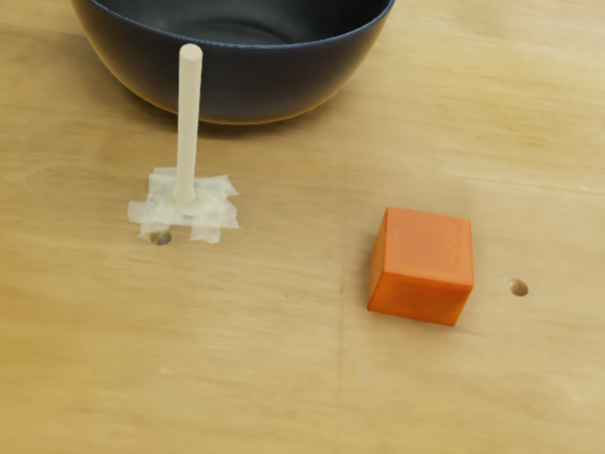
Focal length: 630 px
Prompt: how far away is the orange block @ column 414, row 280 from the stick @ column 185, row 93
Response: roughly 0.109m

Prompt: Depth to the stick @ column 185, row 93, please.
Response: roughly 0.217m

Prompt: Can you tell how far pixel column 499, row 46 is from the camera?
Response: roughly 0.427m

